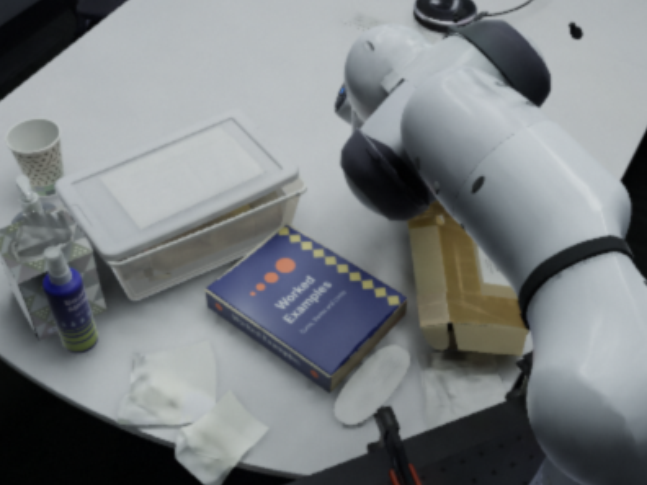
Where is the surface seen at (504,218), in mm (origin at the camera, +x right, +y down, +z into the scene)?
(133, -18, 602)

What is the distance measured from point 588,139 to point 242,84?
2.217 ft

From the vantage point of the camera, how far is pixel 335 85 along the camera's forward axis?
163.4 cm

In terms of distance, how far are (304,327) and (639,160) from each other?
5.969ft

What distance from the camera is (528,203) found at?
591 millimetres

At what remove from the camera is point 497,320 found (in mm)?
1170

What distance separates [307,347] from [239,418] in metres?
0.14

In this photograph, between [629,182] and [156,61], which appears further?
[629,182]

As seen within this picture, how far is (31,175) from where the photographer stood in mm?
1346

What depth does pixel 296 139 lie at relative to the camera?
1517 mm

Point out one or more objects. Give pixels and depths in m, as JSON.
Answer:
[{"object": "white lidded plastic container", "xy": [211, 252], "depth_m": 1.253}, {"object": "white paper", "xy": [187, 183], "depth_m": 1.243}, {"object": "white container lid", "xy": [105, 235], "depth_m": 1.162}, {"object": "blue spray bottle", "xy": [74, 298], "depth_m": 1.089}, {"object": "crumpled white tissue", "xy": [218, 436], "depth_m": 1.080}, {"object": "book", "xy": [293, 317], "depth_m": 1.177}]

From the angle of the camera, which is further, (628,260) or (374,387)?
(374,387)

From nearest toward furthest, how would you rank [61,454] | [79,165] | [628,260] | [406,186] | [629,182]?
[628,260] < [406,186] < [79,165] < [61,454] < [629,182]

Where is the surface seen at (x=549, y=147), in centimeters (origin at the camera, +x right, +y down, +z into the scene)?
(16.7, -7.0, 60.6)

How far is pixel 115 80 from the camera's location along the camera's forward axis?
1623mm

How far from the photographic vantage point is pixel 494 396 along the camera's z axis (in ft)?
3.75

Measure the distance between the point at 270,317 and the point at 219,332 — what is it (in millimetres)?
88

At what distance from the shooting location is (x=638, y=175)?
2.57m
